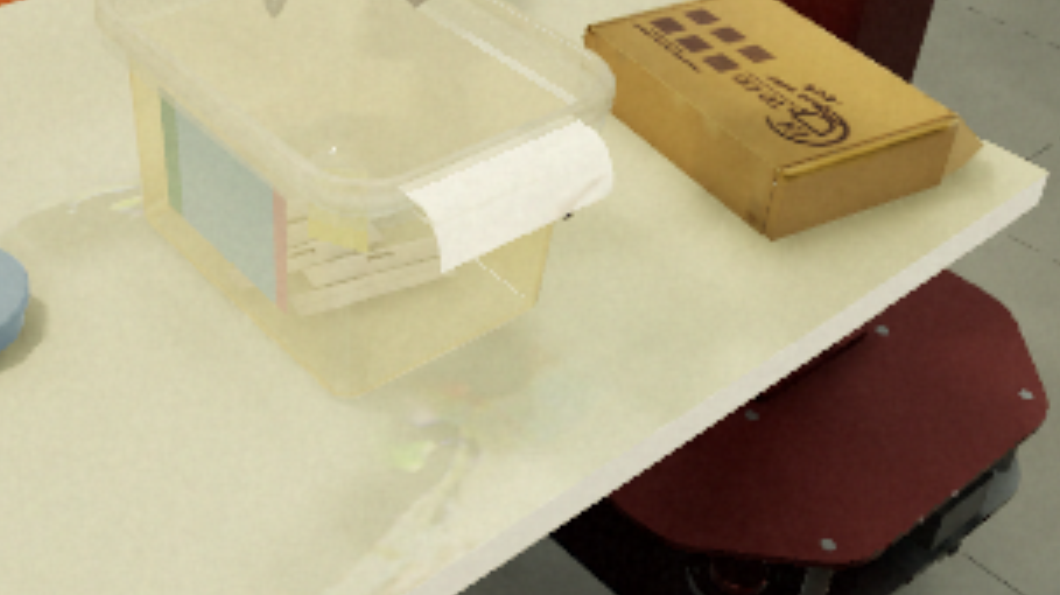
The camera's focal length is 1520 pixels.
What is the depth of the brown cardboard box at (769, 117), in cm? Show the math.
True size: about 22.4 cm
Opposite edges: (612, 17), (898, 199)
Apparent size = sqrt((898 - 612)^2 + (199 - 17)^2) = 339 px
Distance = focal length * true size / apparent size = 1520 * 22.4 / 339 = 100.4 cm
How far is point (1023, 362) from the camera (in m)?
1.49
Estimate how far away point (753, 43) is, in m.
1.03
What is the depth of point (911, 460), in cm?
137.0
